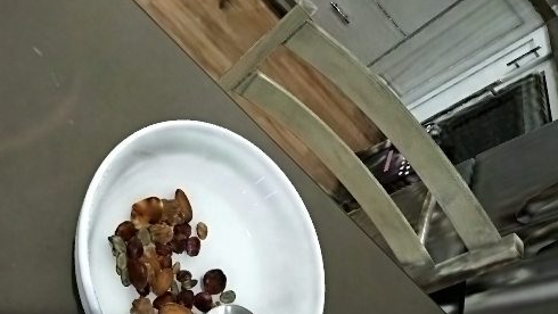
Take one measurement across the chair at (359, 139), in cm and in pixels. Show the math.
Actual span ≈ 43.5 cm
Endpoints: (260, 37), (486, 271)
Span in the image = √((486 − 260)² + (271 − 37)²) = 325 px
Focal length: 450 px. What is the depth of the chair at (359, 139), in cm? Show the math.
Distance = focal length × actual span ÷ span in the image = 450 × 43.5 ÷ 325 = 60.2 cm
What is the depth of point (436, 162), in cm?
62.3
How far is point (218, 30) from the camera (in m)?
1.99
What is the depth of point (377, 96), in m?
0.61
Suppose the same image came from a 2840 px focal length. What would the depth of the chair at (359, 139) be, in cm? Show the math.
Distance = focal length × actual span ÷ span in the image = 2840 × 43.5 ÷ 325 = 380.1 cm
